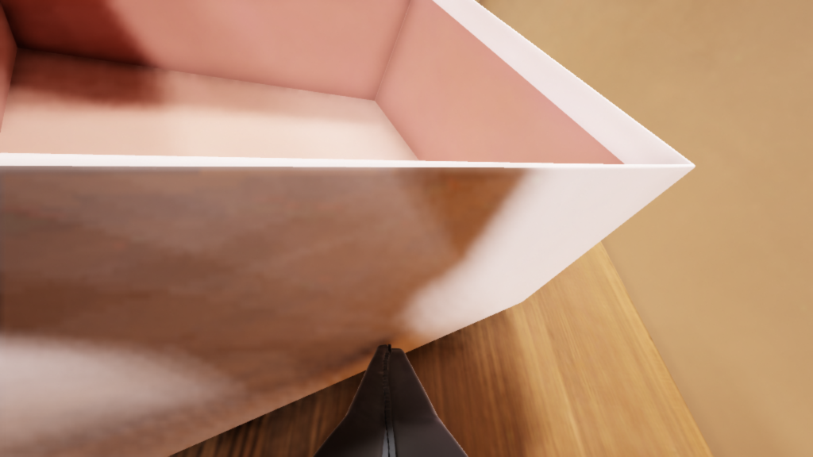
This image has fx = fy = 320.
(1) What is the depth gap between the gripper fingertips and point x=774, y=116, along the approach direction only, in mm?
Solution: 118
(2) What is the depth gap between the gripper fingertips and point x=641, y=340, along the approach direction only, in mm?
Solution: 88
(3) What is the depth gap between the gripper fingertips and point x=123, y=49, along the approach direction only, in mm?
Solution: 115
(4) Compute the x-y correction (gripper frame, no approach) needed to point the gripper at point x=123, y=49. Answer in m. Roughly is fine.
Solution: left 0.13; up 0.09
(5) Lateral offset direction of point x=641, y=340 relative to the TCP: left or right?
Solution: right
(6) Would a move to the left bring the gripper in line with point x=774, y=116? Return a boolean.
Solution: false
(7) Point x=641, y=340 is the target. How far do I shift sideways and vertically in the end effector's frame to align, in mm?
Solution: right 162; down 75
